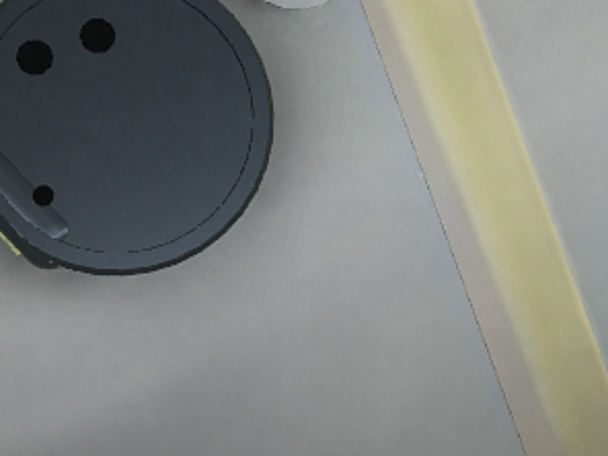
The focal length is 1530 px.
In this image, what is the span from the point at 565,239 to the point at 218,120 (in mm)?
43

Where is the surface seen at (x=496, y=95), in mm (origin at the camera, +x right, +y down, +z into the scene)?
(21, -14, 164)

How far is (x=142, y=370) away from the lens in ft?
0.51

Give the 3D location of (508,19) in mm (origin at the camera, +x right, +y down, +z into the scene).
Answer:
(22, -23, 165)

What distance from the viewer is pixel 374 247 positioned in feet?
0.53

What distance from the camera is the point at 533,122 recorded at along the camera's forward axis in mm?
165

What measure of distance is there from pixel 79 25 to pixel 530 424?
0.06 meters

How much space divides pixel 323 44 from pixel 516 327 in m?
0.04

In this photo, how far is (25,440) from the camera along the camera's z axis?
0.504ft

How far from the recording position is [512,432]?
16.3cm

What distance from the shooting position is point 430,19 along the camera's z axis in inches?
6.43

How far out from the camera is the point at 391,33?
0.533ft

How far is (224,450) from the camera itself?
0.16 metres

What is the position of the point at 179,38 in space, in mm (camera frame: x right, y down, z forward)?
(-12, -18, 146)

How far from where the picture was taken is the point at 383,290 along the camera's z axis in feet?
0.53

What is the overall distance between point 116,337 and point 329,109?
0.03 meters

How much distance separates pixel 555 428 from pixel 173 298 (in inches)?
1.70
